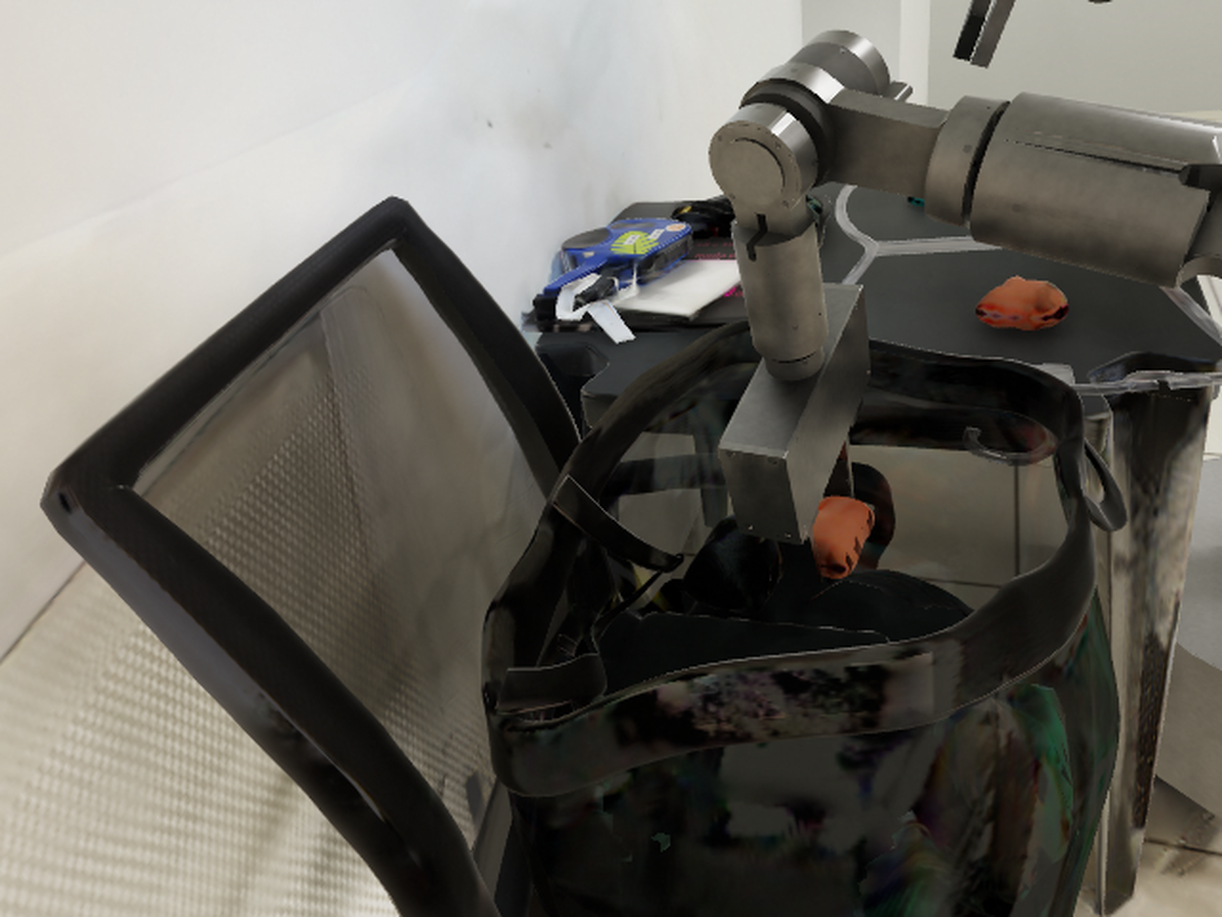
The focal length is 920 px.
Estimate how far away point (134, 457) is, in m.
0.447
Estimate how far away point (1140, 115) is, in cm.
39.8
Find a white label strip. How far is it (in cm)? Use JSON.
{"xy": [608, 319], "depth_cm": 103.0}
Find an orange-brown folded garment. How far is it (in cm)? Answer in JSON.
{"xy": [1051, 308], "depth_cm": 87.3}
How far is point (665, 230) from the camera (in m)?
1.155
